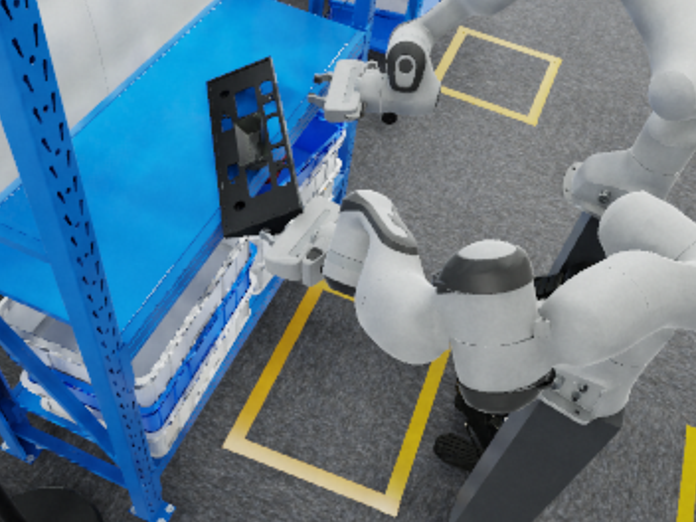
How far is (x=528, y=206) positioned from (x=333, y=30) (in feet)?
3.851

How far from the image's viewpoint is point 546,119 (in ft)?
9.960

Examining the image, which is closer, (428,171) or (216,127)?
(216,127)

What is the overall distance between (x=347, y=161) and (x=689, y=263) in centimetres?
144.7

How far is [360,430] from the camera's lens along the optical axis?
2.004 metres

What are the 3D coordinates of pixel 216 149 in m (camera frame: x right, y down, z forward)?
(-0.282, -0.239, 1.495)

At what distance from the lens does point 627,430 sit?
210.7cm

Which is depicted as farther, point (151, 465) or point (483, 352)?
point (151, 465)

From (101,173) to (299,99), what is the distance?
1.620 ft

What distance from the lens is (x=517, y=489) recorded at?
4.863 ft

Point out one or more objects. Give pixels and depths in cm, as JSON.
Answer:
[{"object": "blue bin", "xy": [226, 307], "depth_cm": 166.8}, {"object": "white bin", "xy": [200, 380], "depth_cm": 168.2}, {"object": "rack", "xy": [149, 173], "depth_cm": 144.5}]

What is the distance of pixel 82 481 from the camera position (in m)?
1.816

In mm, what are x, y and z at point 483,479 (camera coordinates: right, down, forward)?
(299, 483, 1531)

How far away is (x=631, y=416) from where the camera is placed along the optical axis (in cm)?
214.0

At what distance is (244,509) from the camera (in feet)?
5.973

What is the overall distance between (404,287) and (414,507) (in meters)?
1.169

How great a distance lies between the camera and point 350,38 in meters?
1.840

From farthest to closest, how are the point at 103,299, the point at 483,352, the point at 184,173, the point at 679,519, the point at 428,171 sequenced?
the point at 428,171
the point at 679,519
the point at 184,173
the point at 103,299
the point at 483,352
